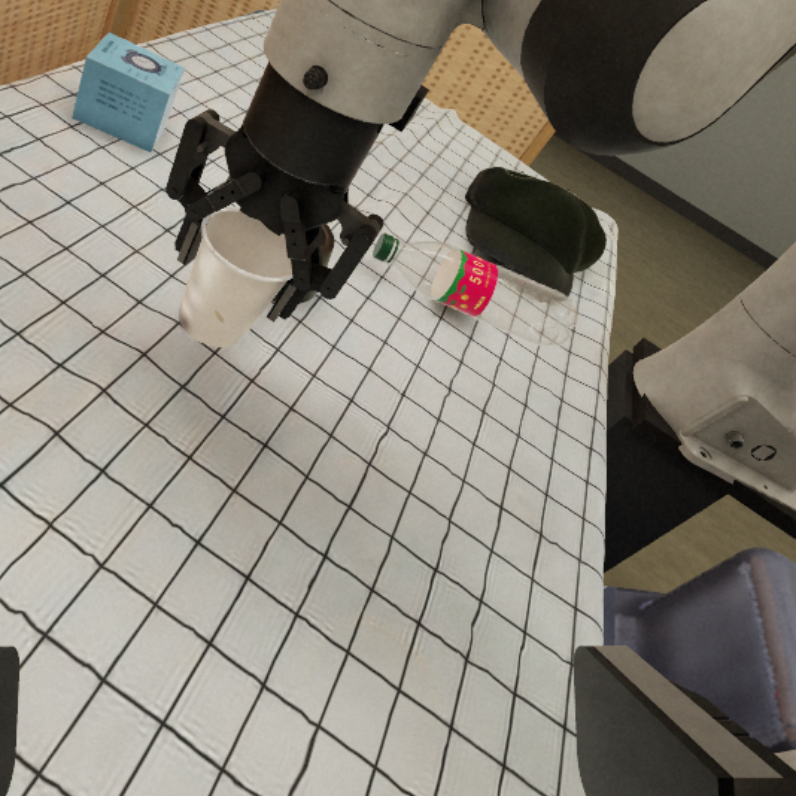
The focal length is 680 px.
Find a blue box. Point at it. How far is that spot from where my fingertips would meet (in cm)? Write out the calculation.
Where the fingertips would meet: at (297, 693), depth ≈ 10.9 cm
Blue box: at (115, 67), depth ≈ 65.1 cm
Ahead = object depth - fingertip depth = 65.1 - 10.9 = 54.2 cm
Right of the fingertips ≈ -18.4 cm
Down from the fingertips ≈ -28.9 cm
Straight-line distance = √(ahead² + right² + down²) = √(54.2² + (-18.4)² + (-28.9)²) = 64.1 cm
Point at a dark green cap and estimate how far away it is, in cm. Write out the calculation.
Position in the image: (540, 224)
Opposite edges: (468, 188), (596, 261)
Apparent span = √((596 - 468)² + (261 - 188)²) = 147 px
Actual span ≈ 20.1 cm
Distance from the camera = focal length · actual span / apparent span = 680 · 20.1 / 147 = 93.0 cm
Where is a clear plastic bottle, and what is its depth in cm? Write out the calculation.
Position in the image: (465, 278)
Opposite edges: (390, 250), (569, 327)
Apparent span = √((569 - 390)² + (327 - 250)²) = 195 px
Actual span ≈ 21.0 cm
Distance from the camera = focal length · actual span / apparent span = 680 · 21.0 / 195 = 73.2 cm
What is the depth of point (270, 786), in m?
0.349
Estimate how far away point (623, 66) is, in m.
0.269
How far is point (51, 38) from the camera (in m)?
1.228
